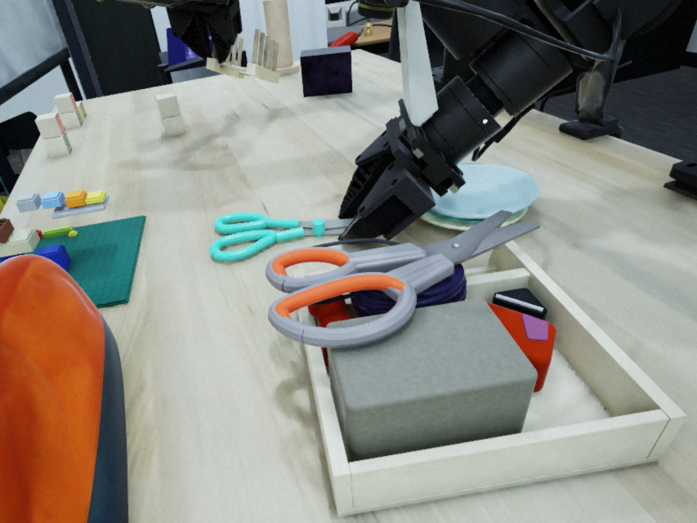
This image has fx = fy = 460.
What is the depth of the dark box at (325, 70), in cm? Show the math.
Physical span: about 9.2 cm
Endpoints: (301, 73), (351, 68)
Span in pixels = sqrt((351 - 301)^2 + (73 - 68)^2) = 50 px
Depth = focal length * physical span / span in pixels = 460 * 9.2 / 50 = 84.6 cm
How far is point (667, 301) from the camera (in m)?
0.330
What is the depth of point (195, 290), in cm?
40.4
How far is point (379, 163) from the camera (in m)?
0.436
